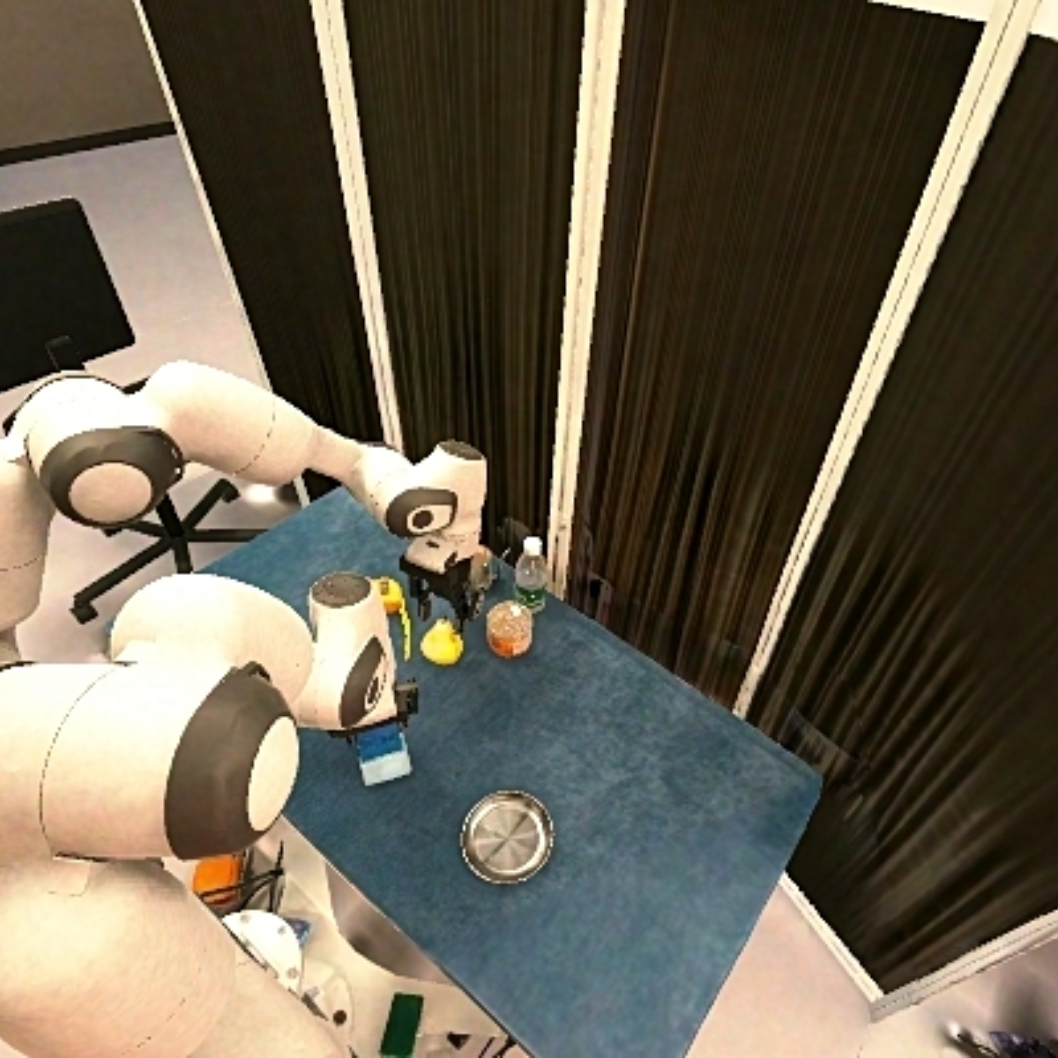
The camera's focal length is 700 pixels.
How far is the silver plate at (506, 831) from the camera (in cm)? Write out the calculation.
True span ≈ 13.9 cm
Opposite edges: (460, 837), (552, 837)
Apparent span = 552 - 460 = 92 px
Distance from the camera = focal length * true span / apparent span = 700 * 13.9 / 92 = 105.8 cm
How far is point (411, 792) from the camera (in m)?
1.096
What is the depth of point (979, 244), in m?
0.730
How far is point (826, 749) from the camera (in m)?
1.290
